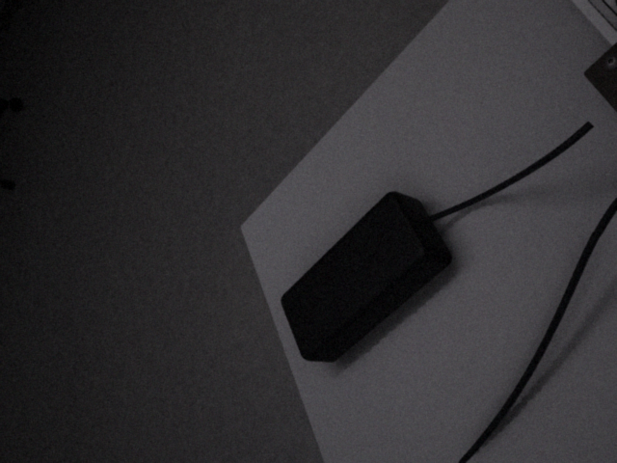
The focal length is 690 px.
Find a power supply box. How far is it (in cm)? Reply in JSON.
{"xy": [387, 251], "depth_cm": 45.5}
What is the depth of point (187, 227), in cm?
189.8
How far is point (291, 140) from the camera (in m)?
1.642
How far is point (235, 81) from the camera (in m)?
1.854
